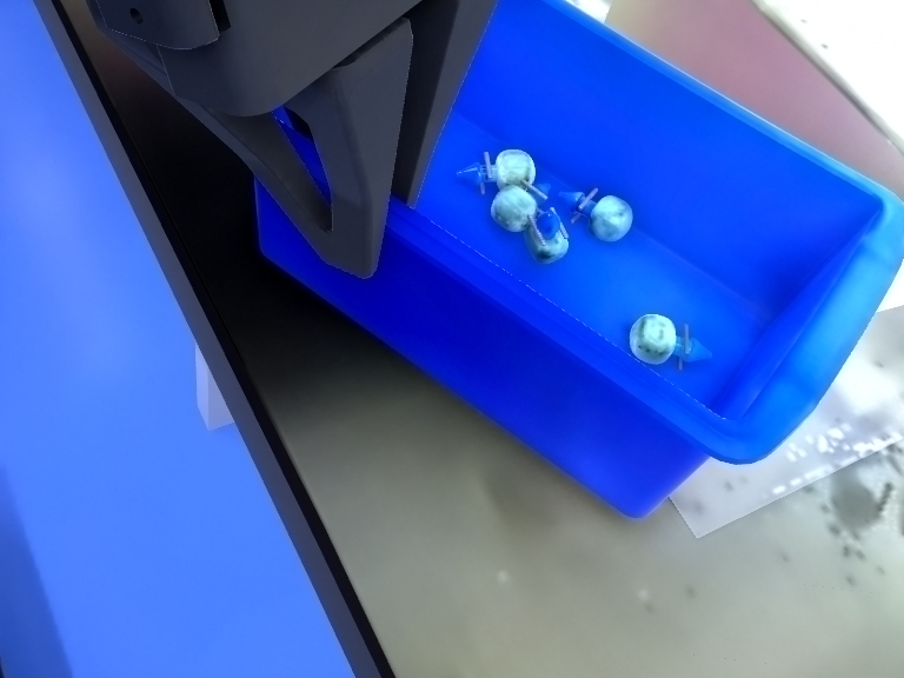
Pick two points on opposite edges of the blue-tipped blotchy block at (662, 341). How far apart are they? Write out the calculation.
Physical size: about 2.4 cm
Opposite edges: (630, 331), (710, 358)
Size in pixels = sqrt((710 - 630)^2 + (358 - 331)^2) = 84 px
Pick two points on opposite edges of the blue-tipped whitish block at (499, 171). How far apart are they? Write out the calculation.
Physical size: about 2.4 cm
Opposite edges: (455, 175), (535, 168)
Size in pixels = sqrt((535 - 455)^2 + (175 - 168)^2) = 80 px
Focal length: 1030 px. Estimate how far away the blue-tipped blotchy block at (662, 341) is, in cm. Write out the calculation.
Distance = focal length * physical size / size in pixels = 1030 * 2.4 / 84 = 29.4 cm
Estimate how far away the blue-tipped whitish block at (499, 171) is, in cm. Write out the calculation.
Distance = focal length * physical size / size in pixels = 1030 * 2.4 / 80 = 30.9 cm
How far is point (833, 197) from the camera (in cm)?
26.5
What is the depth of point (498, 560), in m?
0.248
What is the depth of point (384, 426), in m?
0.263
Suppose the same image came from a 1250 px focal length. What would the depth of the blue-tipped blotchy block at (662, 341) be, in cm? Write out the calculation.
Distance = focal length * physical size / size in pixels = 1250 * 2.4 / 84 = 35.7 cm
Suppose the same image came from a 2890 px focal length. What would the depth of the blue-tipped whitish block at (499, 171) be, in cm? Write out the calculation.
Distance = focal length * physical size / size in pixels = 2890 * 2.4 / 80 = 86.7 cm
